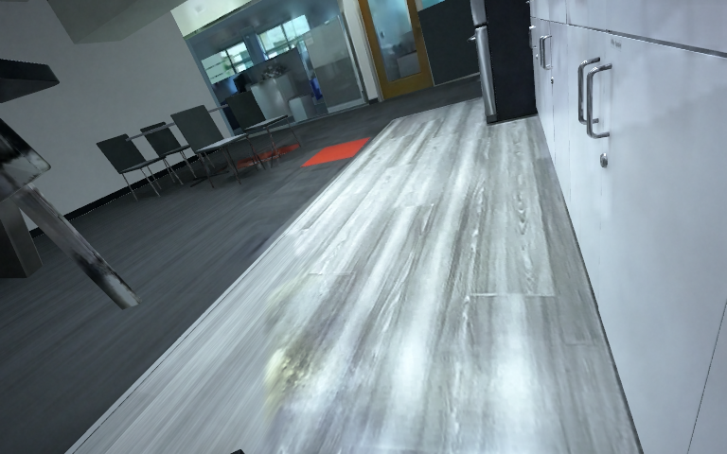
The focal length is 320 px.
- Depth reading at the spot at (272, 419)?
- 31.5 inches.
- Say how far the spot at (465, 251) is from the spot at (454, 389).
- 21.3 inches.
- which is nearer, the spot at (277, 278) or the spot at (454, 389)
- The spot at (454, 389).
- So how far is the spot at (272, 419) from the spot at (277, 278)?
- 26.1 inches.
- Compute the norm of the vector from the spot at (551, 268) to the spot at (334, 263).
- 31.2 inches.
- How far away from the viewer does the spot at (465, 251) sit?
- 45.8 inches.
